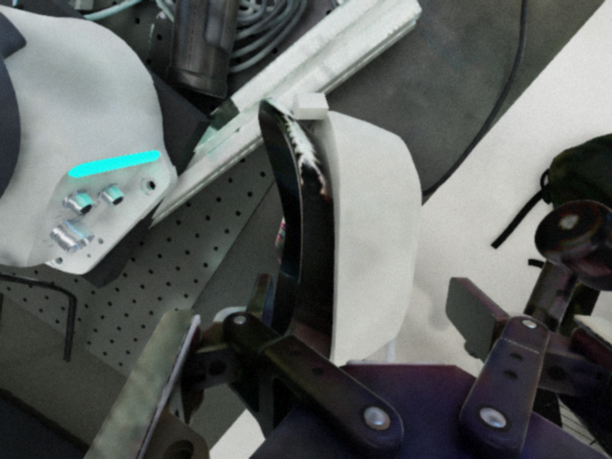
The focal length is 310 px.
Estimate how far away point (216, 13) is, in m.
0.248
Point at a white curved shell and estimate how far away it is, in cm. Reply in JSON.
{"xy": [349, 240], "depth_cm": 16.9}
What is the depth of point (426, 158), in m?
0.304
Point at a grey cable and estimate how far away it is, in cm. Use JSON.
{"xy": [266, 11], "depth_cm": 26.3}
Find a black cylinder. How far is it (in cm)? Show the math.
Pixel: (202, 37)
Opposite edges: (172, 40), (232, 49)
Span in pixels = sqrt((232 - 172)^2 + (49 - 40)^2) = 61 px
Real span ≈ 4.9 cm
Distance = focal length * real span / span in pixels = 310 * 4.9 / 61 = 24.9 cm
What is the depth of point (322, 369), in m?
0.081
